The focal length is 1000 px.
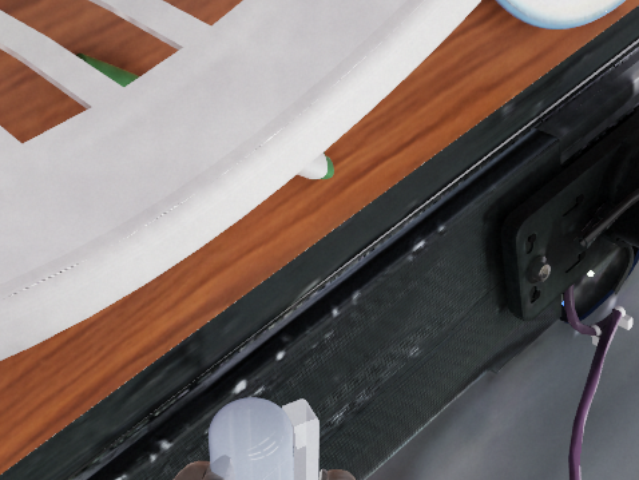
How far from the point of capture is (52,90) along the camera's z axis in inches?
12.90

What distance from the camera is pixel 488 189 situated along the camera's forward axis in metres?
0.508

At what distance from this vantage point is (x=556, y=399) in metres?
0.638

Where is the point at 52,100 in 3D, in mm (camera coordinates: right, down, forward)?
(-86, -45, 329)

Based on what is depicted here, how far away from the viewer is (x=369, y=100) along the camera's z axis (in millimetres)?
183

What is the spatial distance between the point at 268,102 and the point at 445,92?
29.0 centimetres

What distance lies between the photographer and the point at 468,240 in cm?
50.8

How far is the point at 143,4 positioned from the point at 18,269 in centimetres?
7.6

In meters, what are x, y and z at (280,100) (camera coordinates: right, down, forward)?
(-0.007, -0.025, 0.180)

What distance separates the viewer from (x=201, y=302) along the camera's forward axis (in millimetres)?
405

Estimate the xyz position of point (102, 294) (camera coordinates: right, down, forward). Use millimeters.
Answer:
(-34, 9, 159)

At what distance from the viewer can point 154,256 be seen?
16.3 centimetres

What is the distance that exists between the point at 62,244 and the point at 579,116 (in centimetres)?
43.0

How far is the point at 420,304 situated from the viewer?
1.641ft

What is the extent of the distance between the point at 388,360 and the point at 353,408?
0.098 feet

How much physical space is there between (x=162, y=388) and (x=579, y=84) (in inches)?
11.52

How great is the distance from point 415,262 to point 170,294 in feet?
0.459

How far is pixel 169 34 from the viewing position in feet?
0.656
